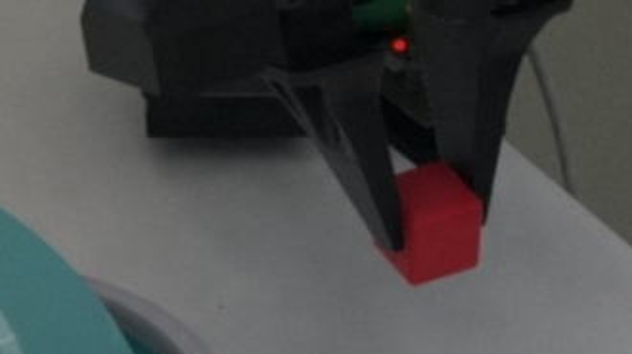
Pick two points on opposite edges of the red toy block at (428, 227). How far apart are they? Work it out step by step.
Physical size: about 3.5 cm
Endpoints: (411, 168), (444, 277)
Size in the image = sqrt((444 - 411)^2 + (277 - 168)^2) = 114 px
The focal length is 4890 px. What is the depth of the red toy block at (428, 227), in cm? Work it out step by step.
Distance from the camera = focal length * physical size / size in the image = 4890 * 3.5 / 114 = 150.1 cm
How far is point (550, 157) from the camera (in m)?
2.943
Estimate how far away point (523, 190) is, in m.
1.642
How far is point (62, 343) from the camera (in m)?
1.273
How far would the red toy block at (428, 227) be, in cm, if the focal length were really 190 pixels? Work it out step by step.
Distance from the camera = focal length * physical size / size in the image = 190 * 3.5 / 114 = 5.8 cm
